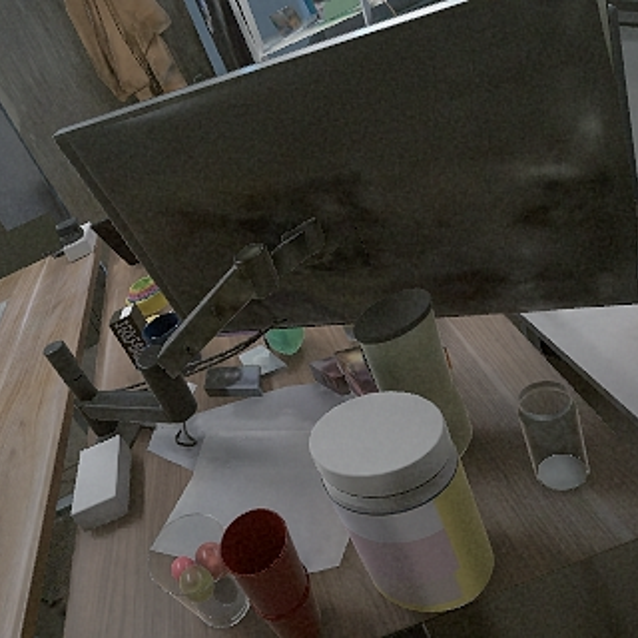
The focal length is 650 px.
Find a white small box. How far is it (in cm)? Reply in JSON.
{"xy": [90, 511], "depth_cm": 91.8}
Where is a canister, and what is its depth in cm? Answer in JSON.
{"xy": [357, 457], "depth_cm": 55.6}
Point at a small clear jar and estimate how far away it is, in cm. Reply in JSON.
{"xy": [559, 415], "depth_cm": 62.9}
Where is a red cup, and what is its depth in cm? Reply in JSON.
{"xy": [252, 549], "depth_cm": 67.5}
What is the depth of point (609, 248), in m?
0.661
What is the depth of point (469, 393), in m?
0.852
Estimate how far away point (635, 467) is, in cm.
67.0
